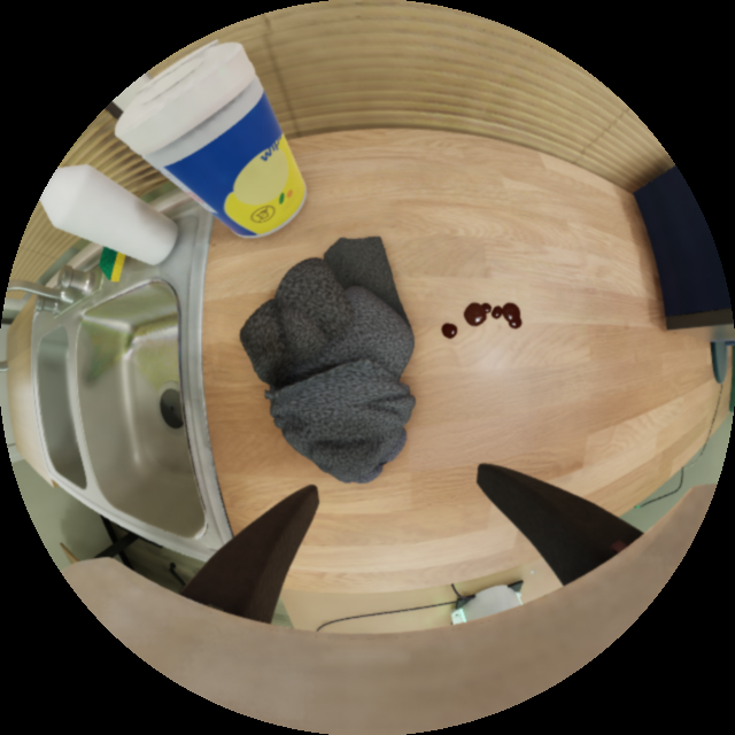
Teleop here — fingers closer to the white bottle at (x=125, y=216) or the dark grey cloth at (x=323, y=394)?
The closer one is the dark grey cloth.

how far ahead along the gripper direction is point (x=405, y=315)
Around 12.1 centimeters forward.

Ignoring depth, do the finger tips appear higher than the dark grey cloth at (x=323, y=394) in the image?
No.

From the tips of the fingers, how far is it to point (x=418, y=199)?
It's 28.7 centimeters.

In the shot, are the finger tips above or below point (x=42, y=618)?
The finger tips appear above point (x=42, y=618) in the shot.

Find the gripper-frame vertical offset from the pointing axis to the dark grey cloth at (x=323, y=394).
It's 4.2 centimeters up.

